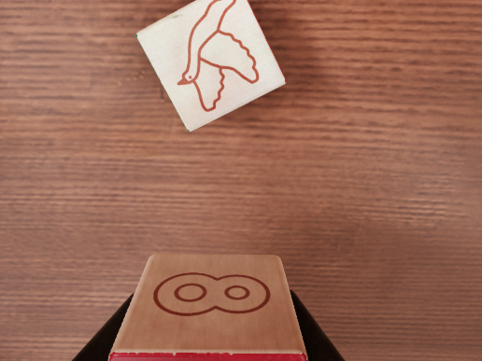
**Question:** how should the end effector move to reach the white cube at pixel x=239, y=62, relative to itself
Tell me briefly.
**Answer:** You'd move 0.006m right, 0.048m up and 0.036m forward.

